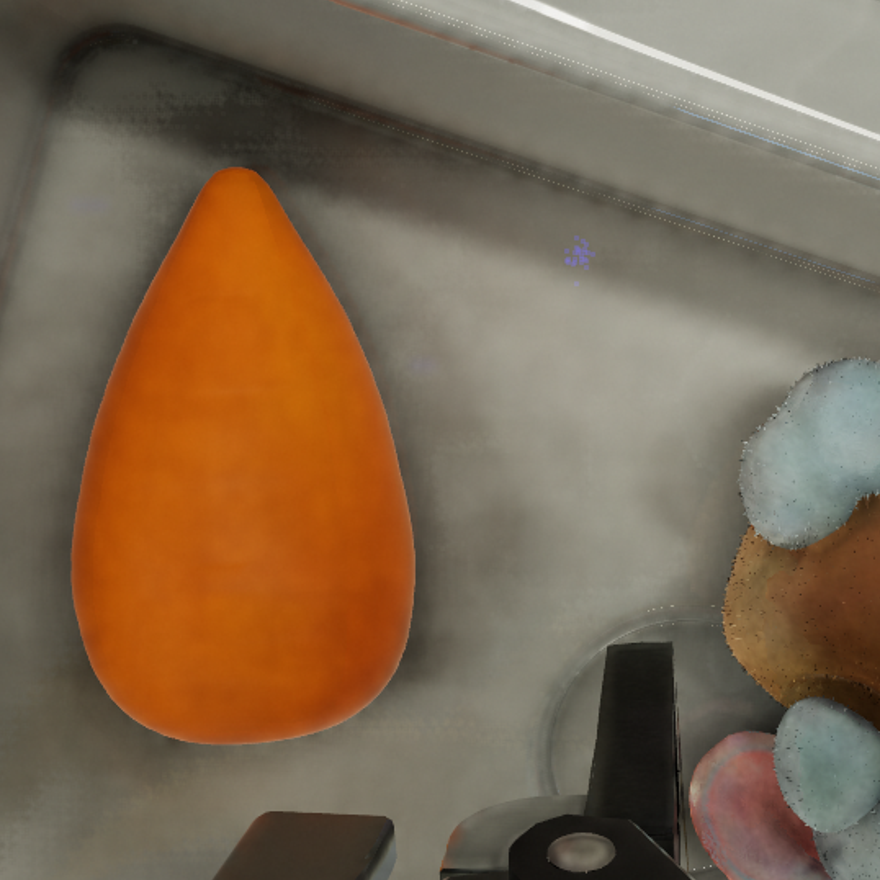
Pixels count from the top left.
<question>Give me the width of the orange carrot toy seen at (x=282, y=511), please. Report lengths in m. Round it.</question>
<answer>0.04 metres</answer>
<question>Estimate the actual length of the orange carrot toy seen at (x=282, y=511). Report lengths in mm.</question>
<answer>68 millimetres</answer>
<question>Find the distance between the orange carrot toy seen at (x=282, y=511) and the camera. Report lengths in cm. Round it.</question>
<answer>18 centimetres</answer>
